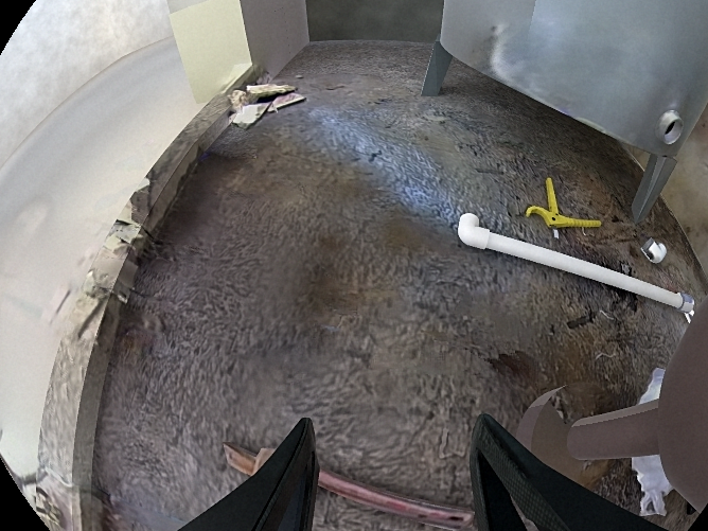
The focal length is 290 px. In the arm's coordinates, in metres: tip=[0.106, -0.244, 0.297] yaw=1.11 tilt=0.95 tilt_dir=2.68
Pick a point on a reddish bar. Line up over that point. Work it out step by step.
Reddish bar: at (388, 498)
Spot straight below the gripper: (378, 430)
Error right in the image ≈ 0.012 m
Error up in the image ≈ -0.094 m
Image right, in the arm's axes = (cos(yaw), sin(yaw)) = (cos(1.11), sin(1.11)) = (0.445, 0.896)
Image up, in the arm's axes = (-sin(yaw), cos(yaw)) = (-0.896, 0.445)
Move = error right · image right + error up · image up = 0.012 · (0.445, 0.896) + (-0.094) · (-0.896, 0.445) = (0.090, -0.031) m
Goal = tip + move = (0.106, -0.244) + (0.090, -0.031) = (0.196, -0.275) m
Distance to move = √(0.090² + (-0.031)²) = 0.095 m
Lined up before the move (within 0.02 m)? 0.095 ≥ 0.02, so no
